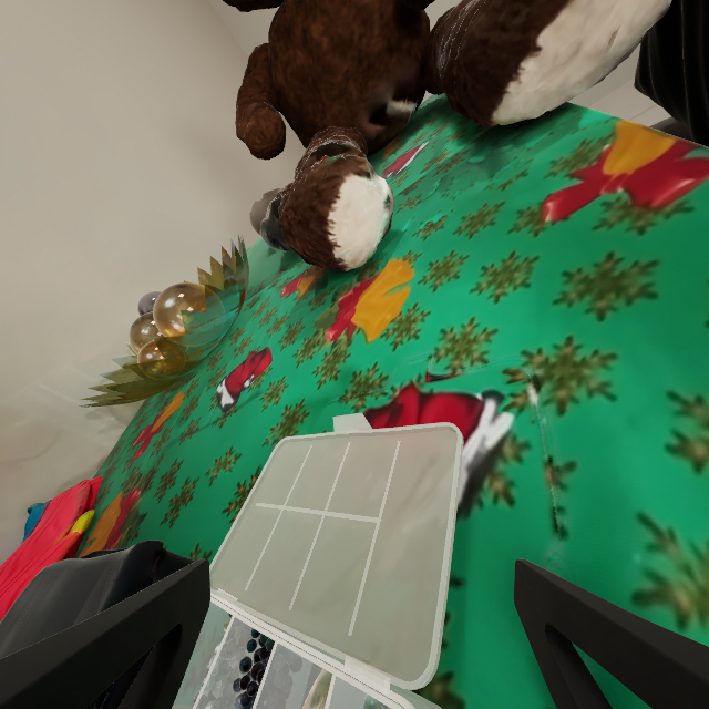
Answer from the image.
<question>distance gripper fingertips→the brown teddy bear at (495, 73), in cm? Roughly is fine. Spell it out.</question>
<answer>forty-one centimetres</answer>
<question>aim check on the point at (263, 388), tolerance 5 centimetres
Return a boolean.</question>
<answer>false</answer>
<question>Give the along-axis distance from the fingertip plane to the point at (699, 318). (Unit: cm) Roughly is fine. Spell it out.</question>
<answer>four centimetres</answer>
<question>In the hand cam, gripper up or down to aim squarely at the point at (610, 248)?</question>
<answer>up</answer>
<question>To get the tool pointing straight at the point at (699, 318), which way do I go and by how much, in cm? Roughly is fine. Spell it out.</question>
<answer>right by fourteen centimetres and up by eight centimetres</answer>
